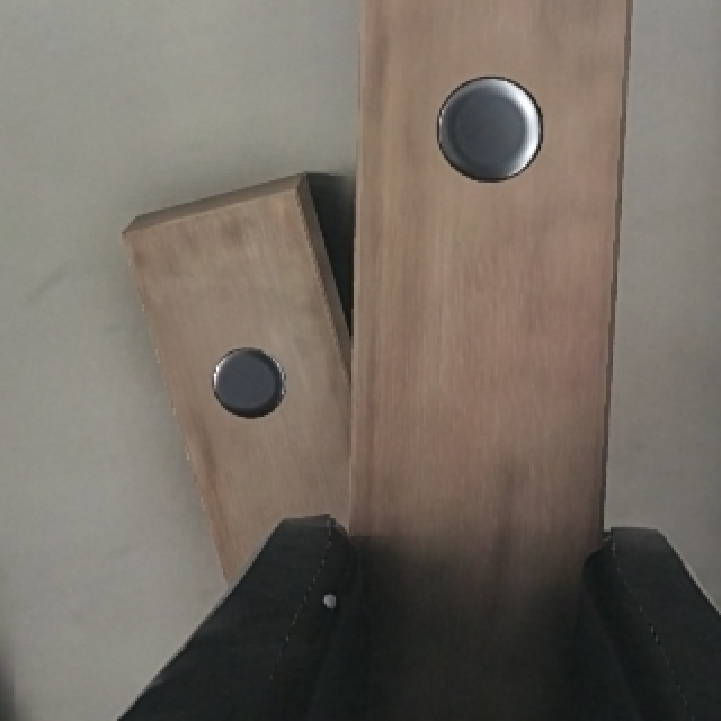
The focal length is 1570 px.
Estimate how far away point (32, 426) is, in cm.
16.1
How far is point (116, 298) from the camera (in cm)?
15.8
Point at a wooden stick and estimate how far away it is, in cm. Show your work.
Pixel: (487, 591)
Edges: (353, 299), (614, 305)
Apparent size = √((614 - 353)² + (305 - 299)²) = 261 px
Actual size ≈ 1.8 cm
Distance from the camera = focal length × actual size / apparent size = 1570 × 1.8 / 261 = 10.8 cm
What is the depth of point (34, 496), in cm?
16.3
